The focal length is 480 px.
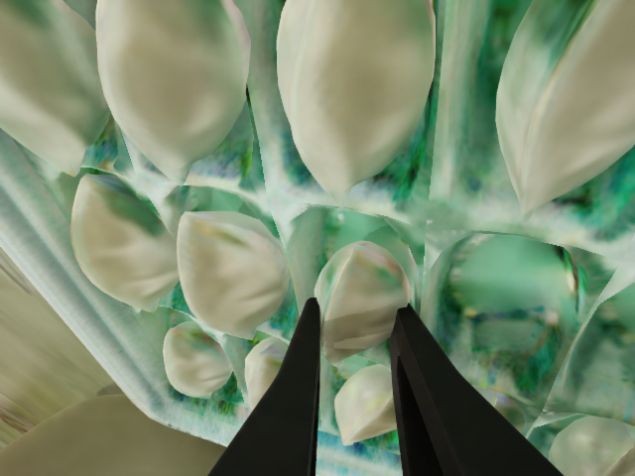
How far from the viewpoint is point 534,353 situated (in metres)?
0.131

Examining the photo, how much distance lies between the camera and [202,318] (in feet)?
0.426

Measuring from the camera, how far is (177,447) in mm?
239

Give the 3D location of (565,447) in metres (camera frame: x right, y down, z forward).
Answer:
(0.075, 0.063, 0.143)

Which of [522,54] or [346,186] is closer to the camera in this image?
[522,54]

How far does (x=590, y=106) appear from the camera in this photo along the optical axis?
6.5 centimetres

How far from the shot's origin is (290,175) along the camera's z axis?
0.104 metres

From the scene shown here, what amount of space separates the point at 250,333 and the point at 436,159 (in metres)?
0.084

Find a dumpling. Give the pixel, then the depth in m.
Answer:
(347, 290), 0.109 m

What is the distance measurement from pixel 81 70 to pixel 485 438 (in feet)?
0.333

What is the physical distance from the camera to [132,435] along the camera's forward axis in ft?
0.796

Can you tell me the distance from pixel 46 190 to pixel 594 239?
13.5 centimetres

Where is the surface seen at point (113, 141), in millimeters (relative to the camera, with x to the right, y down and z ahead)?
(-53, -25, 123)

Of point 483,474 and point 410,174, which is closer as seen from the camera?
point 483,474

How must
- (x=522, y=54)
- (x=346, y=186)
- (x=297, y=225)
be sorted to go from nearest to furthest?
(x=522, y=54)
(x=346, y=186)
(x=297, y=225)

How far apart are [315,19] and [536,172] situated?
0.040 meters

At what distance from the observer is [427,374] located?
94mm

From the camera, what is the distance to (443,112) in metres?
0.081
